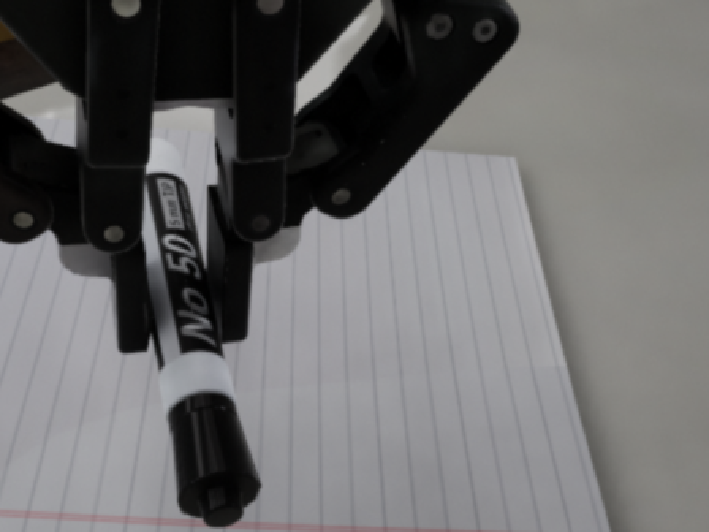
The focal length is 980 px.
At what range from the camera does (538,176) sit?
0.406 meters

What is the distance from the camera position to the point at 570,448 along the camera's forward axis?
294 millimetres

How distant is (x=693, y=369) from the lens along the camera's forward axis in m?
0.337

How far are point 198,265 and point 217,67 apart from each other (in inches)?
2.92

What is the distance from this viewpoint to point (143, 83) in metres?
0.179

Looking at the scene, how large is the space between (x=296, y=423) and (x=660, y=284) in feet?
0.516

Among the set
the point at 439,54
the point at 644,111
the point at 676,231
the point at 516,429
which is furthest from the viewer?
the point at 644,111

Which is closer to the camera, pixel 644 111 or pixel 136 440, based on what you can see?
pixel 136 440

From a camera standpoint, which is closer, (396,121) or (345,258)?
(396,121)

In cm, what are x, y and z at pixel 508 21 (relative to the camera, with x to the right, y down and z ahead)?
(3.1, -4.9, 19.9)

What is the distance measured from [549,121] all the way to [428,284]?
134 millimetres

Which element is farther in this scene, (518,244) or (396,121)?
(518,244)

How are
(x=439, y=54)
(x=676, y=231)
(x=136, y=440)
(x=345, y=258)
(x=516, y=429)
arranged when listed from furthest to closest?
(x=676, y=231) > (x=345, y=258) > (x=516, y=429) > (x=136, y=440) > (x=439, y=54)

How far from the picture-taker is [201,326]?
235 millimetres

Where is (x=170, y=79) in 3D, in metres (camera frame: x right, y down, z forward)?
(-0.035, -0.036, 0.188)

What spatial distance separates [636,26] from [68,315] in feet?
1.123

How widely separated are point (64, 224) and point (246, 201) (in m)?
0.040

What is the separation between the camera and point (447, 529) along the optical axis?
0.876ft

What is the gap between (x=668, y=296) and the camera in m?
0.363

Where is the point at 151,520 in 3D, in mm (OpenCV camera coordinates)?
(-55, 68, 258)

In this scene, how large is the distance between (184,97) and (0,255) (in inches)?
6.32

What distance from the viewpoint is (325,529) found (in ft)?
0.860

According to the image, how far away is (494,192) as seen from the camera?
0.384 m
